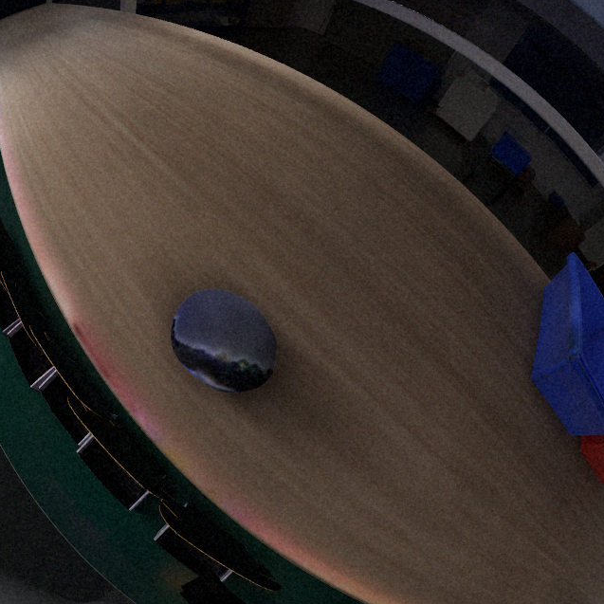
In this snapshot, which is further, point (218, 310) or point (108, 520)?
point (108, 520)

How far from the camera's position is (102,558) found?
0.39 metres

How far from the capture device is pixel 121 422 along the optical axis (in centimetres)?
56.4

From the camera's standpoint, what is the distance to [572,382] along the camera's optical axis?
0.578 feet

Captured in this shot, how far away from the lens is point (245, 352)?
0.14 meters

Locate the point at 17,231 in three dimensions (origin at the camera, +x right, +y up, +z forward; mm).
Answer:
(-964, 237, 652)

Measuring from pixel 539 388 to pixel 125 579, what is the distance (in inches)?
34.02

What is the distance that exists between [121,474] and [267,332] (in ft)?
2.14

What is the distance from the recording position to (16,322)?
1.673 feet

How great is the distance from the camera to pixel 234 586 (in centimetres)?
45.1

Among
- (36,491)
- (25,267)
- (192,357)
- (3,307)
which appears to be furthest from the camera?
(25,267)

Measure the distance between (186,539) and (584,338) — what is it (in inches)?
25.73

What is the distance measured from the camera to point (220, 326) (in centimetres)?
13.7

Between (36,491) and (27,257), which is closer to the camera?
(36,491)

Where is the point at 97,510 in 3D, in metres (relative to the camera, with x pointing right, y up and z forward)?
(-0.470, -0.479, 0.443)

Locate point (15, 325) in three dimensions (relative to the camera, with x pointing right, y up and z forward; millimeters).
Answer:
(-745, -62, 512)

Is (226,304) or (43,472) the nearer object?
(226,304)

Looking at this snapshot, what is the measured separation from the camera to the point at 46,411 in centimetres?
50.0

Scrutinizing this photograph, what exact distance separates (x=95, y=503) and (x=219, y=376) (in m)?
0.69

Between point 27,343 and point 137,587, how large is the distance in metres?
0.67

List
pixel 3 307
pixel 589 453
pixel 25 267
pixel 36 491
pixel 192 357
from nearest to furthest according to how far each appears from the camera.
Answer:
pixel 192 357 < pixel 589 453 < pixel 36 491 < pixel 3 307 < pixel 25 267

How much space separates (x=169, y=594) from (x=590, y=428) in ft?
2.76

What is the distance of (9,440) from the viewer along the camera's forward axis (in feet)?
1.38
